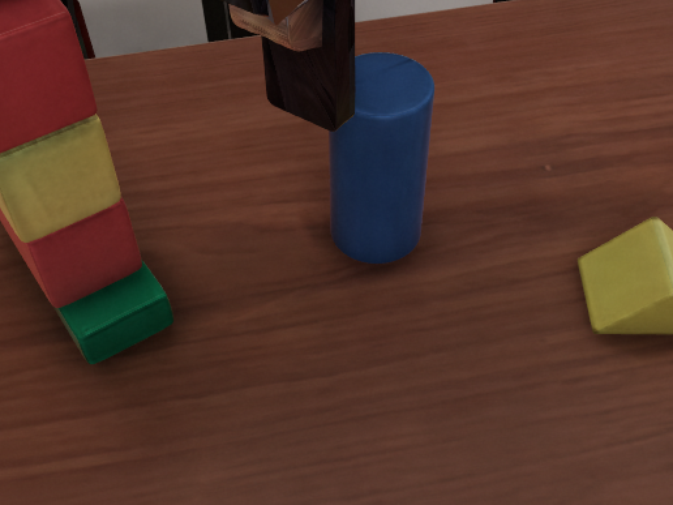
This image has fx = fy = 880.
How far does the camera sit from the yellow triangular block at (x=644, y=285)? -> Approximately 255 millimetres
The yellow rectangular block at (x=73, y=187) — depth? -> Approximately 225 millimetres
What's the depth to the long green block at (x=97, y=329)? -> Approximately 248 millimetres
